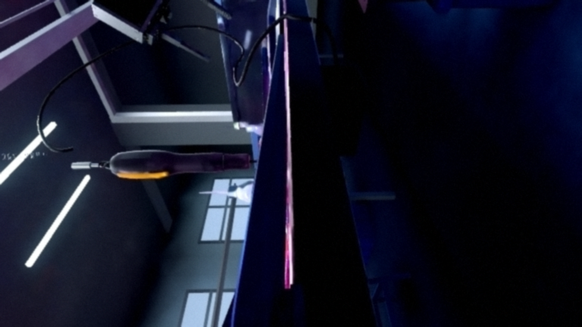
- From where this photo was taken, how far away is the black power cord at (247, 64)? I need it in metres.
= 0.39
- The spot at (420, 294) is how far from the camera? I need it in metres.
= 1.68
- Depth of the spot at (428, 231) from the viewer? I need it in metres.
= 1.58
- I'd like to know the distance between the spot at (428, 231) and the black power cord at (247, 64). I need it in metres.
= 1.50
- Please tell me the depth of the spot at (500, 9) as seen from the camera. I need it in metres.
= 1.03
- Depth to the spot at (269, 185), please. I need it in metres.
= 0.09
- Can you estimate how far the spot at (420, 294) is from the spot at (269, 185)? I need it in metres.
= 1.89
